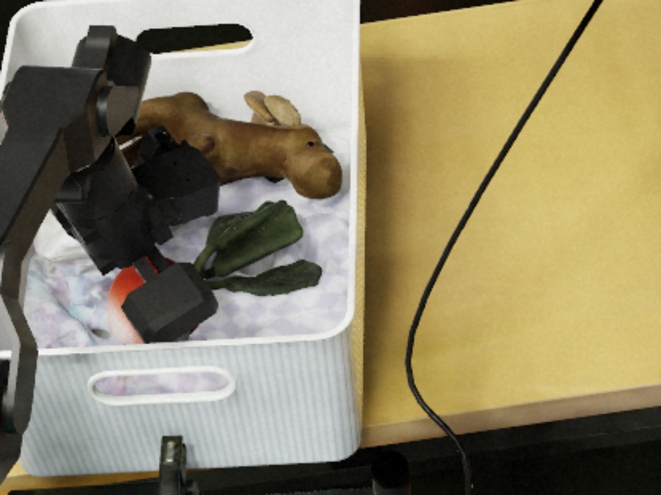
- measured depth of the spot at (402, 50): 1.95 metres
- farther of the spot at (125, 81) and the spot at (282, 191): the spot at (282, 191)
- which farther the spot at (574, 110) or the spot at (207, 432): the spot at (574, 110)
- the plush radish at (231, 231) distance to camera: 1.73 metres
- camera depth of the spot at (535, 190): 1.82 metres
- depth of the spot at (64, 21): 1.81 metres
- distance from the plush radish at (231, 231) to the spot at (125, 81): 0.20 metres
